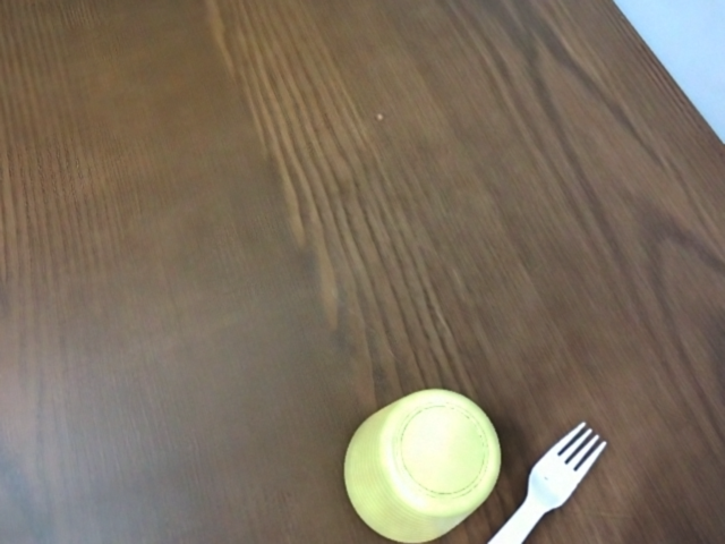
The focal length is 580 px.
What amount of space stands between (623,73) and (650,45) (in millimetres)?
44

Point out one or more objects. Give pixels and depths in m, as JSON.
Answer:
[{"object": "yellow cup", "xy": [409, 448], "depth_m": 0.261}, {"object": "white fork", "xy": [547, 492], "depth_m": 0.337}]

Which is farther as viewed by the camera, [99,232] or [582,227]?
[582,227]

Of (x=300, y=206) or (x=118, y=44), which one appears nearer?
(x=300, y=206)

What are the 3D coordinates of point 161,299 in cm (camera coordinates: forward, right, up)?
(36.7, -12.7, -1.8)

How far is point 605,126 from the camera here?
1.529 feet

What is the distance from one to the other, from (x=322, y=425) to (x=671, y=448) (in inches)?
8.50

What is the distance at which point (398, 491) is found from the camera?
0.26 meters

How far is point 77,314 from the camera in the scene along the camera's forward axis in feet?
1.17

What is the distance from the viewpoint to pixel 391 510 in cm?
27.5

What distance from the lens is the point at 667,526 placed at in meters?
0.34

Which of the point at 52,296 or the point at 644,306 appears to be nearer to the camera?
the point at 52,296

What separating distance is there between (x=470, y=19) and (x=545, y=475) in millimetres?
373

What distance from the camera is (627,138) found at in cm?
46.3

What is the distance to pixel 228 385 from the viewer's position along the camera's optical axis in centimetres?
34.9

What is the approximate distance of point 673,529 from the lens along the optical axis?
0.34m

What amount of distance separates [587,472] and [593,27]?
38.0 centimetres

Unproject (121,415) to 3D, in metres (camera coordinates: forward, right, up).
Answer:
(0.336, -0.139, -0.083)
